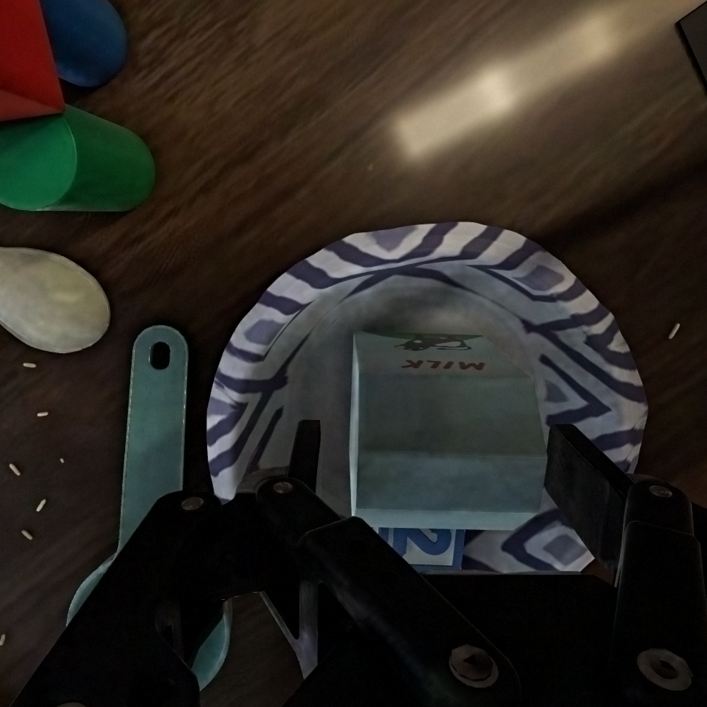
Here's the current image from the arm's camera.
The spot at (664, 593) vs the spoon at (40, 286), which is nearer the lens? spot at (664, 593)
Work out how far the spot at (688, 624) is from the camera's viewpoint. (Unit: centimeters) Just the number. 7.5
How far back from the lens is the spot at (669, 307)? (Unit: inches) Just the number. 8.2
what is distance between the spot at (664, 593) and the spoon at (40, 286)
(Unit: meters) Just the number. 0.199
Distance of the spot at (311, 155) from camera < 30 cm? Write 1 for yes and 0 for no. 1
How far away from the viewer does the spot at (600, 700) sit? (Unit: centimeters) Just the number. 7.0
